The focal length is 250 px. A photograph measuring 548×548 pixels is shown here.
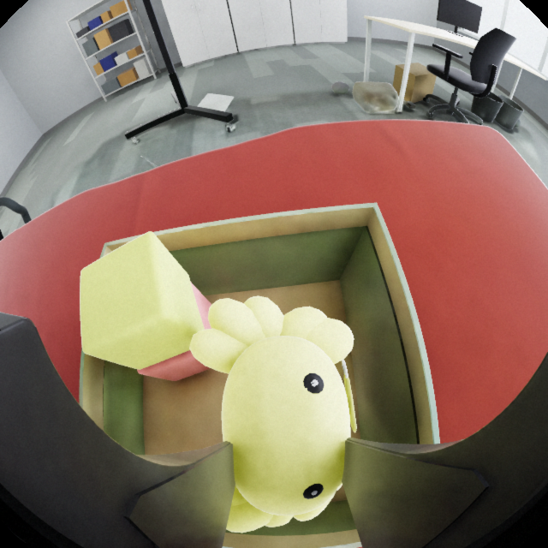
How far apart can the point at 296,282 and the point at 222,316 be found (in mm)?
131

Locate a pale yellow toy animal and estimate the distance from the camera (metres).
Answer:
(277, 436), 0.080 metres

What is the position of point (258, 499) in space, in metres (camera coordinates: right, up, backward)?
(-0.006, -0.092, -0.074)

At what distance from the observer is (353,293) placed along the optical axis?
0.713 feet

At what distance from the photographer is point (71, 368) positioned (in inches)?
9.07

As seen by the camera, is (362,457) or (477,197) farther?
(477,197)

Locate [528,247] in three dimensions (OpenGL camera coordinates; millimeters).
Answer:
(361, 37, -228)

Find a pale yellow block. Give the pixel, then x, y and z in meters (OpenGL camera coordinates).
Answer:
(153, 288), at (-0.061, -0.007, -0.119)

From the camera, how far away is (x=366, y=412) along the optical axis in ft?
0.568

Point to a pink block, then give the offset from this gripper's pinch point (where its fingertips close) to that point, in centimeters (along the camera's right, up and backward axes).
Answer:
[179,363], offset (-7.5, 1.5, -6.9)

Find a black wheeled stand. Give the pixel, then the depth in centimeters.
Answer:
(223, 117), 159.9 centimeters

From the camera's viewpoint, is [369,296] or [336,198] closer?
[369,296]

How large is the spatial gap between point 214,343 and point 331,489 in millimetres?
84

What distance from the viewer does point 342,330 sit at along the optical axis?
0.125 metres

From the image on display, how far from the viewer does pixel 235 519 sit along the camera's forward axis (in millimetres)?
76

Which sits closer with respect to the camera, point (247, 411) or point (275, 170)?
point (247, 411)

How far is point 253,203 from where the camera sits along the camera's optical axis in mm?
306

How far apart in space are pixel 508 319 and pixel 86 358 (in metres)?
0.418

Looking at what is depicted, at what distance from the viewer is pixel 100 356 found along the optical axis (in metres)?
0.118

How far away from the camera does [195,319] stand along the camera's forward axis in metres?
0.155

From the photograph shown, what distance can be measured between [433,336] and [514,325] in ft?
0.389
